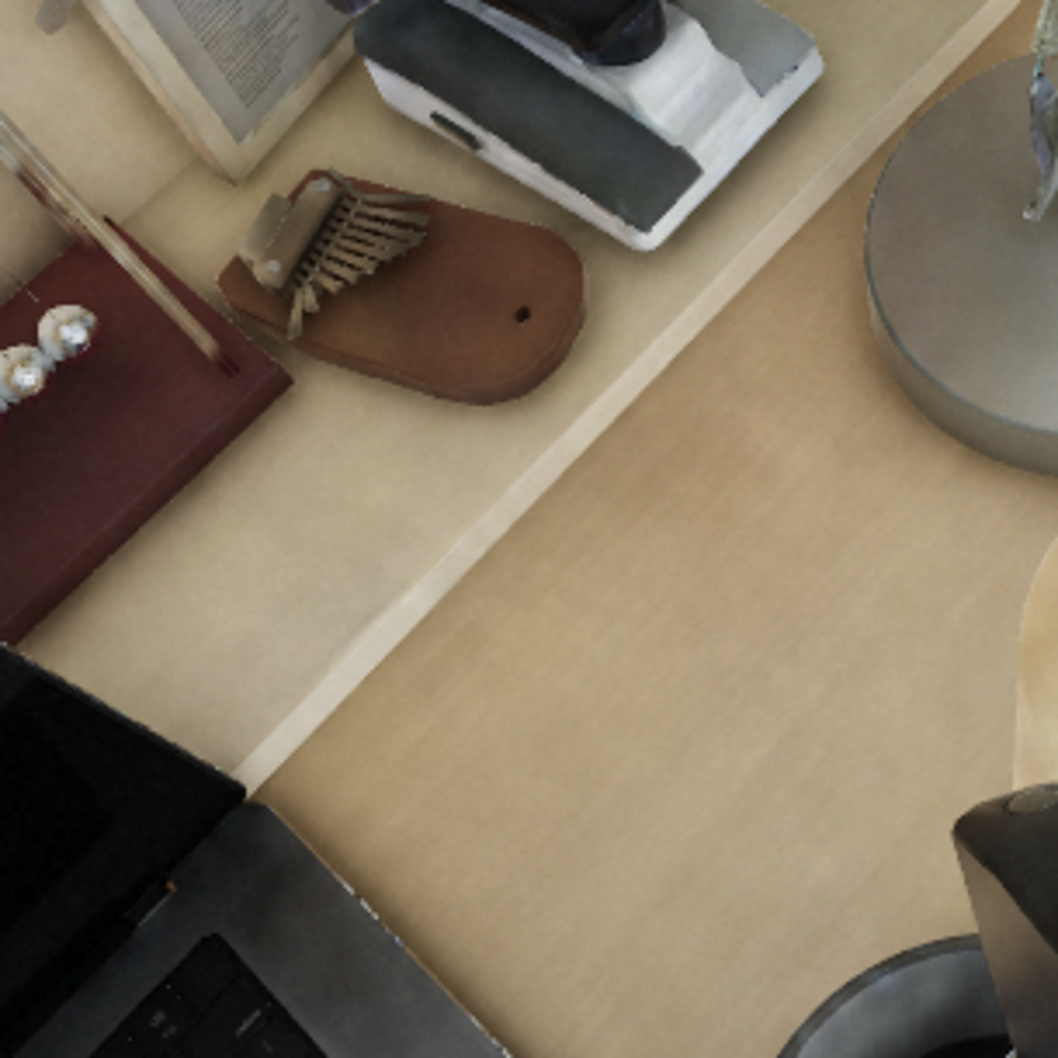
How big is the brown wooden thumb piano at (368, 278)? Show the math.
True size ≈ 14.1 cm
Opposite edges: (240, 243), (578, 336)
Size in pixels = √((578 − 240)² + (336 − 243)²) = 351 px
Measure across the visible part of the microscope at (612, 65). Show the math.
True size ≈ 18.0 cm
Opposite edges: (368, 65), (821, 65)
Size in pixels = 821 − 368 = 453 px
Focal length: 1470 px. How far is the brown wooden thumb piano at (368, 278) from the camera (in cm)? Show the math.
Distance from the camera = focal length × true size / size in pixels = 1470 × 14.1 / 351 = 59.1 cm
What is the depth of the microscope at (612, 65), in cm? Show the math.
Distance from the camera = focal length × true size / size in pixels = 1470 × 18.0 / 453 = 58.4 cm
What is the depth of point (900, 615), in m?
0.51
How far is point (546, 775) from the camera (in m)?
0.50
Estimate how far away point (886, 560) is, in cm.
51.9
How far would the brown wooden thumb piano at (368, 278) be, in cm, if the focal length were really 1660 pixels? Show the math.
Distance from the camera = focal length × true size / size in pixels = 1660 × 14.1 / 351 = 66.7 cm
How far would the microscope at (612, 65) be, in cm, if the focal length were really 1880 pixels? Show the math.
Distance from the camera = focal length × true size / size in pixels = 1880 × 18.0 / 453 = 74.7 cm
